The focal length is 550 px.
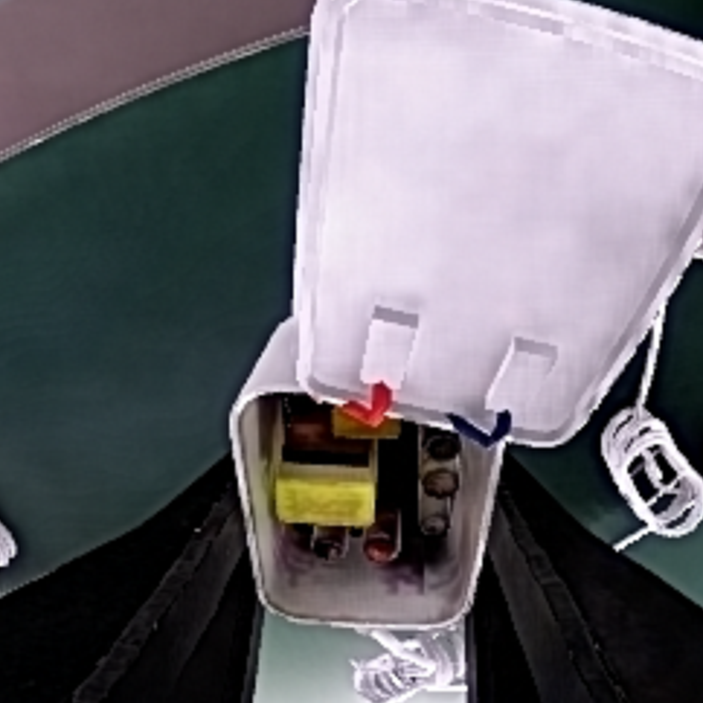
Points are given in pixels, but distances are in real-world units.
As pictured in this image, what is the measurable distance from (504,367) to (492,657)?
56 millimetres

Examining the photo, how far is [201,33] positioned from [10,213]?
9.4 centimetres

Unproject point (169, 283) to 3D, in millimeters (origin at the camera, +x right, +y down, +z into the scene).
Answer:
(-59, -21, 170)

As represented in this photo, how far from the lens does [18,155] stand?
5.89 inches

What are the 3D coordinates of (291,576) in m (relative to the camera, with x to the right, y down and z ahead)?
(-0.010, 0.041, 0.094)

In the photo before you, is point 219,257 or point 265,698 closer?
point 219,257

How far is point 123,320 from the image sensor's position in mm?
178

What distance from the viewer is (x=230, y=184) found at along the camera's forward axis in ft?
0.506

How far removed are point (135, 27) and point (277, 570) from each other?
0.449 ft

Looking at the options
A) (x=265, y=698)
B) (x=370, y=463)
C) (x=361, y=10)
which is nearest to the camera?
(x=361, y=10)

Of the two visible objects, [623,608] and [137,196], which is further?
[137,196]

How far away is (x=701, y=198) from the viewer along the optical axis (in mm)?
33

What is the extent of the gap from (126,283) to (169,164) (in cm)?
4.4

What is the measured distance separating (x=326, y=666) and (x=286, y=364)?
279 millimetres

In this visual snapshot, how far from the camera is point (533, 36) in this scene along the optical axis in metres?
0.028

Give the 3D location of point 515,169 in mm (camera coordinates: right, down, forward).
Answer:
(12, -12, 36)

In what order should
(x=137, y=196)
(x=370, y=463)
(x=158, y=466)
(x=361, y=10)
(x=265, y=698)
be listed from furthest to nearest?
1. (x=265, y=698)
2. (x=158, y=466)
3. (x=137, y=196)
4. (x=370, y=463)
5. (x=361, y=10)

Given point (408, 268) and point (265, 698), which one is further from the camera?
point (265, 698)

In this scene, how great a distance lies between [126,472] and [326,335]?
0.190m

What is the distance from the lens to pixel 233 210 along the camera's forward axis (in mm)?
158

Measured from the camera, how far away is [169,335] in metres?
0.180

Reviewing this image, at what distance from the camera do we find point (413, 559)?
0.324ft

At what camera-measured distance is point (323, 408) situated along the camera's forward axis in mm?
89
